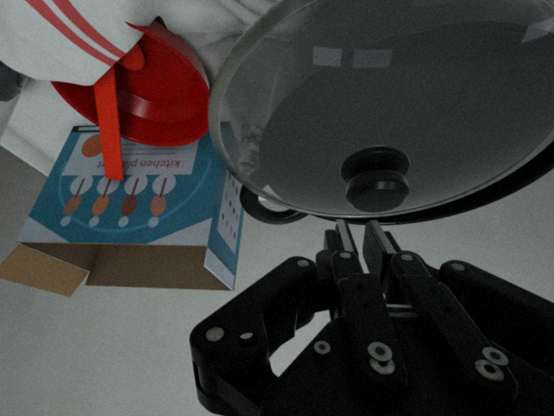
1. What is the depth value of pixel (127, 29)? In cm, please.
23.0cm
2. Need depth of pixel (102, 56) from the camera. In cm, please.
24.9cm
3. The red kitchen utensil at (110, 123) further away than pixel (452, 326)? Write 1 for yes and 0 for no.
1
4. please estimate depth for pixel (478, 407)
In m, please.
0.068m
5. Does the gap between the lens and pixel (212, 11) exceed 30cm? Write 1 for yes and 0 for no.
0
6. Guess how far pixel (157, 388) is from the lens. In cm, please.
49.1cm
